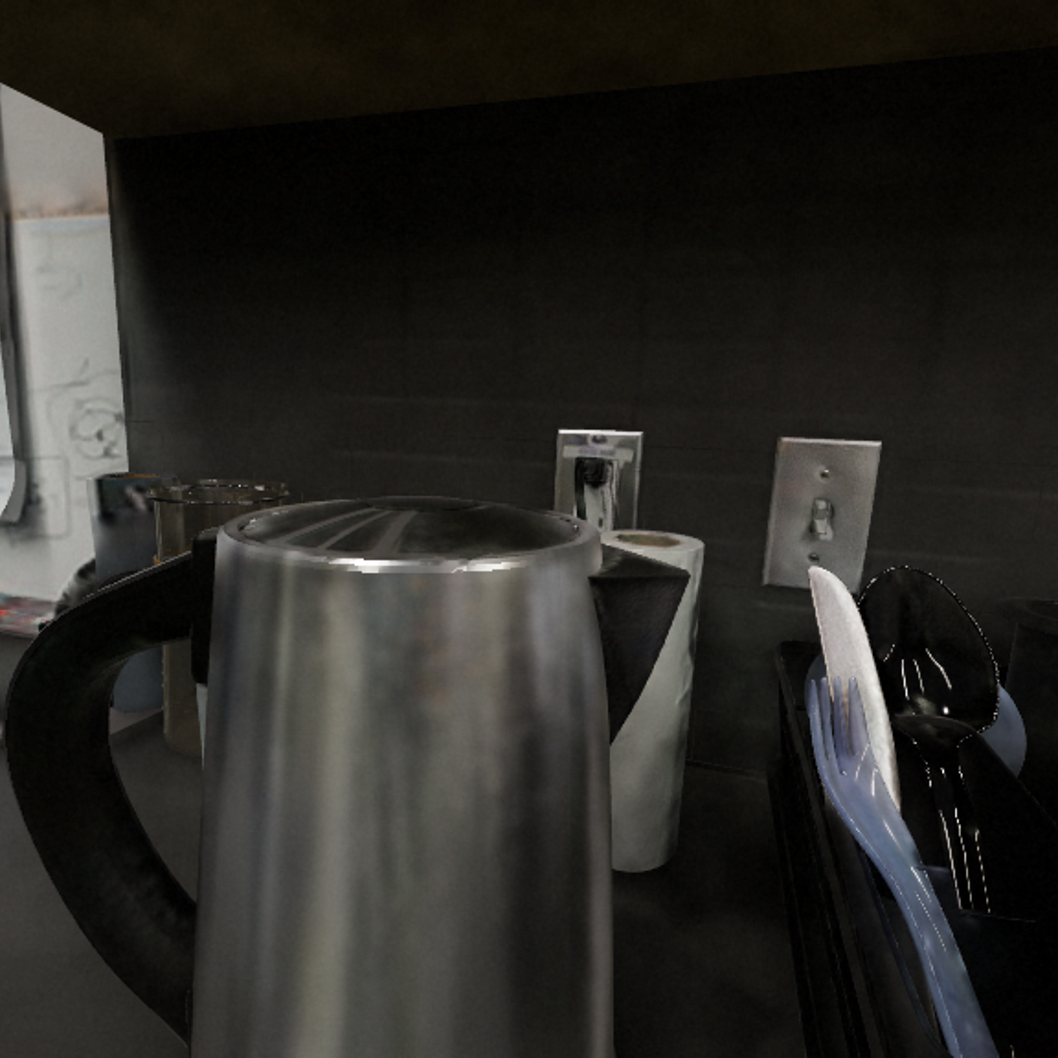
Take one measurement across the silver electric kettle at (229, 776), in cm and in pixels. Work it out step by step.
Physical size: about 20.1 cm
Endpoints: (9, 776), (609, 776)
Size in pixels = 609 - 9 = 600 px
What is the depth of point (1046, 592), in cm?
40.4
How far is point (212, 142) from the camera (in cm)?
51.4
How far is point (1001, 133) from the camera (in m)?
0.37
